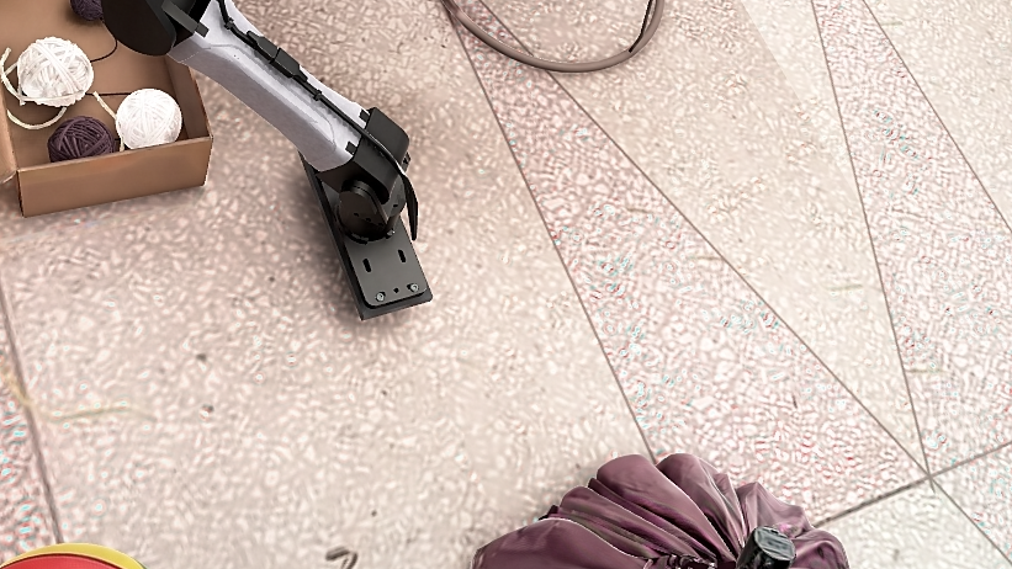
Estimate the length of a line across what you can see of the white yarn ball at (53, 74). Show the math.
True size ≈ 7.5 cm
Opposite edges: (27, 48), (78, 99)
Size in the image = sqrt((78 - 27)^2 + (99 - 48)^2) = 72 px
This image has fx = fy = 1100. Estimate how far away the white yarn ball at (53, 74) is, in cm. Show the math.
Depth = focal length * true size / size in the image = 1100 * 7.5 / 72 = 114.6 cm
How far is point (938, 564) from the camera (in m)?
1.197
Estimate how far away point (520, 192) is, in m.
1.302
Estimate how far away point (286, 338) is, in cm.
115.3
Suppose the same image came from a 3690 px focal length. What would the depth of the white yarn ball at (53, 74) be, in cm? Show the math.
Depth = focal length * true size / size in the image = 3690 * 7.5 / 72 = 384.4 cm
